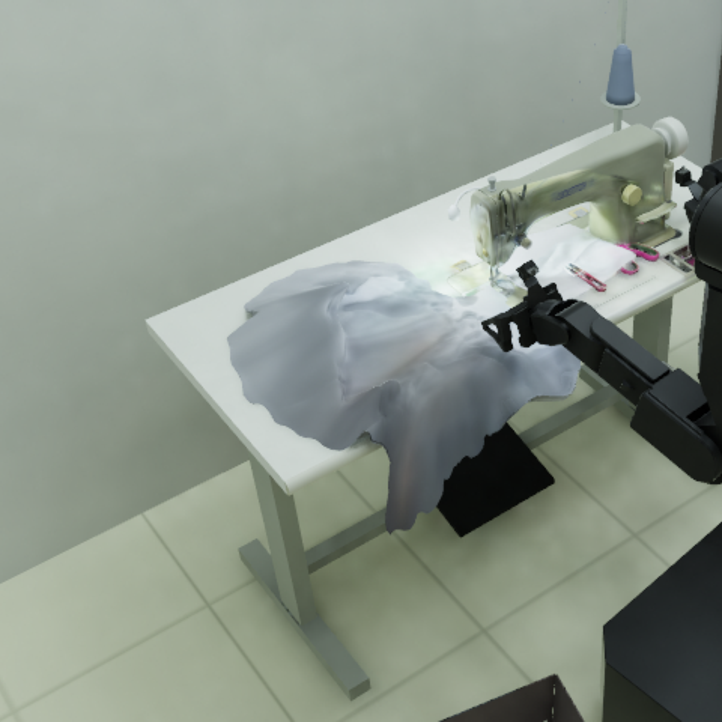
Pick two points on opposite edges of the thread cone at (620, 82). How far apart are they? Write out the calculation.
Physical span: about 13.2 cm
Opposite edges: (620, 43), (620, 104)
Apparent span = 104 - 43 = 61 px
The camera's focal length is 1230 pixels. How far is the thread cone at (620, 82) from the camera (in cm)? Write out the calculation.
Depth = focal length * physical span / apparent span = 1230 * 13.2 / 61 = 266.2 cm
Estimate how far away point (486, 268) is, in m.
2.487
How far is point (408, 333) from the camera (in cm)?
228.9
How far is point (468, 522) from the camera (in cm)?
287.2
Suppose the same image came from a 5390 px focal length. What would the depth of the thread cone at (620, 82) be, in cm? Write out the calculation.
Depth = focal length * physical span / apparent span = 5390 * 13.2 / 61 = 1166.4 cm
